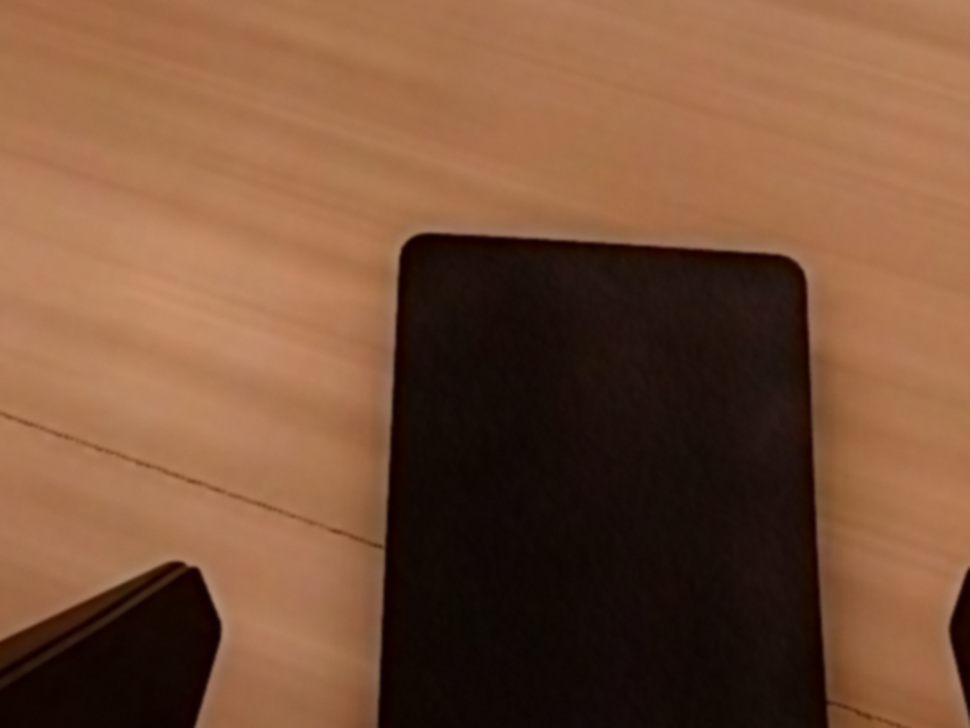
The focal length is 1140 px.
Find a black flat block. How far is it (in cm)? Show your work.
Position in the image: (538, 707)
Edge pixels: (385, 574), (817, 574)
Span in the image = 817 - 385 = 432 px
Actual span ≈ 5.4 cm
Depth = focal length · actual span / span in the image = 1140 · 5.4 / 432 = 14.2 cm
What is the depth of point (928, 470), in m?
0.176
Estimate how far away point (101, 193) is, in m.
0.194
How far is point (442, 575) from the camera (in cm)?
14.2
